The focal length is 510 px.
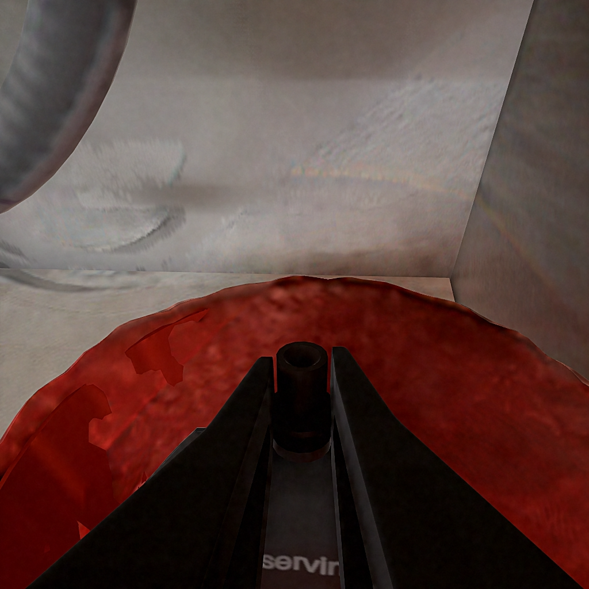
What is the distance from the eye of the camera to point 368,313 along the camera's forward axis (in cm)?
27.1

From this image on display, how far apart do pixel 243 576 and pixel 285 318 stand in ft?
0.617

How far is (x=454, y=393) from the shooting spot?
0.274 meters

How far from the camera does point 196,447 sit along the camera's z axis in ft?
0.244

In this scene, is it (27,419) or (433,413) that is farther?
(433,413)

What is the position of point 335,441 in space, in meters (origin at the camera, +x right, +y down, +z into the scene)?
(0.008, 0.030, 0.101)

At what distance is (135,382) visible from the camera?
0.252 meters

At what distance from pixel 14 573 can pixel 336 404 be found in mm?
184

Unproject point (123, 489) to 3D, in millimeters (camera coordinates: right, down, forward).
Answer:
(-91, 103, 267)

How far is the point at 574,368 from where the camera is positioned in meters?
0.305

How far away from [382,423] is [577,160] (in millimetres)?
297

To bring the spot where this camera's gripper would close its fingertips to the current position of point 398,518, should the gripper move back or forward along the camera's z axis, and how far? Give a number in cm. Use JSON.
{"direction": "back", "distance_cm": 6.1}

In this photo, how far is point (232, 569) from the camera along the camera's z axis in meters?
0.092

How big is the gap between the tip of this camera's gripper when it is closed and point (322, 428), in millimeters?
14

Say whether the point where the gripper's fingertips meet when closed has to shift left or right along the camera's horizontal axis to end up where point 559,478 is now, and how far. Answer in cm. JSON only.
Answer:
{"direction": "right", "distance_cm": 12.4}

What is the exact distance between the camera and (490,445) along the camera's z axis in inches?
10.66

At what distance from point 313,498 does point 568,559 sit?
0.609 ft

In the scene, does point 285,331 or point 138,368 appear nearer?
point 138,368

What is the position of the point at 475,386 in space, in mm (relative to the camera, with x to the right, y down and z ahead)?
(95, 48, 264)

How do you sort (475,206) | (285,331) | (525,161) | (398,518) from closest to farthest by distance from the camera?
(398,518) < (285,331) < (525,161) < (475,206)

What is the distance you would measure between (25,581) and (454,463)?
8.94 inches

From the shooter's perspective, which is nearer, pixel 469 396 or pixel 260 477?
pixel 260 477

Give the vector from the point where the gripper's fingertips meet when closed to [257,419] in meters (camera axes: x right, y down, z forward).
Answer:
(-0.008, 0.003, -0.031)

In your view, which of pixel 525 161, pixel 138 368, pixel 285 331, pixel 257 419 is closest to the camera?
pixel 257 419

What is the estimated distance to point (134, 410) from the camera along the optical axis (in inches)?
10.16

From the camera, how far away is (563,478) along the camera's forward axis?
239 millimetres
